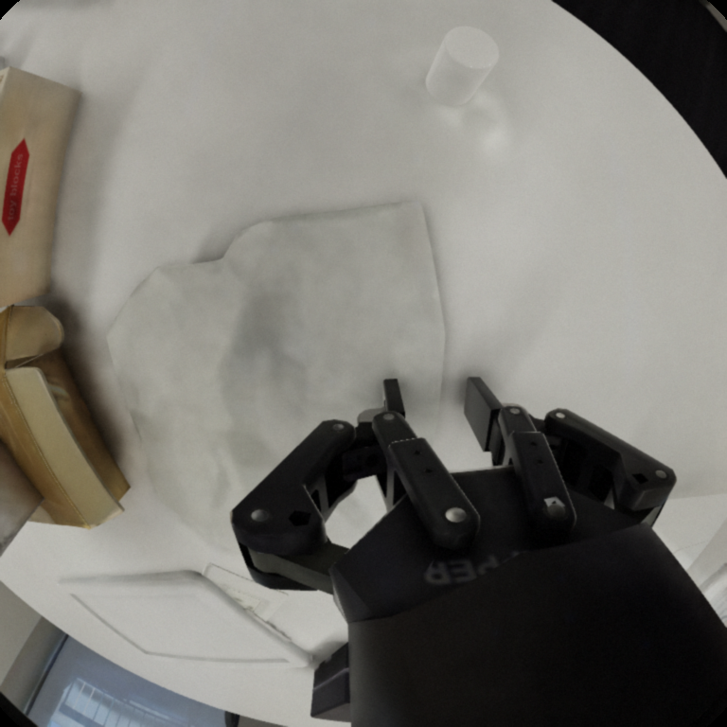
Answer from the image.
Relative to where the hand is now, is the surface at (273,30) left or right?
Left
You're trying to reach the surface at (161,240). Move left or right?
Left
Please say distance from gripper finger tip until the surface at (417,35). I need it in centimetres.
Roughly 18.5 centimetres
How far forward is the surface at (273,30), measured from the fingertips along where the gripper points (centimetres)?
Roughly 0.6 centimetres
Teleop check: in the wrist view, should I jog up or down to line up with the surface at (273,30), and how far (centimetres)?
Up by 19.1 centimetres
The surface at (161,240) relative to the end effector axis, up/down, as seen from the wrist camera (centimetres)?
Up by 8.2 centimetres
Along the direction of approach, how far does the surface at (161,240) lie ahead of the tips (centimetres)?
Roughly 0.5 centimetres
